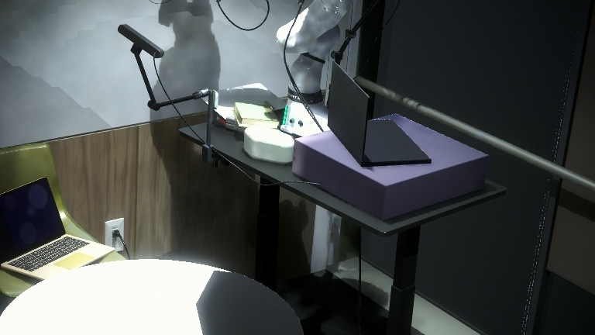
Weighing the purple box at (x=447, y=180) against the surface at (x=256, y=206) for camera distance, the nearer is the purple box at (x=447, y=180).
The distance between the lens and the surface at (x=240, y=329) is 276 cm.
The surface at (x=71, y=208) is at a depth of 440 cm.
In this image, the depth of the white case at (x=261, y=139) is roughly 393 cm.
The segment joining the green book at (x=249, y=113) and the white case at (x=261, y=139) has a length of 25 cm.
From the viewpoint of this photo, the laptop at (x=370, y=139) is 382 cm away.
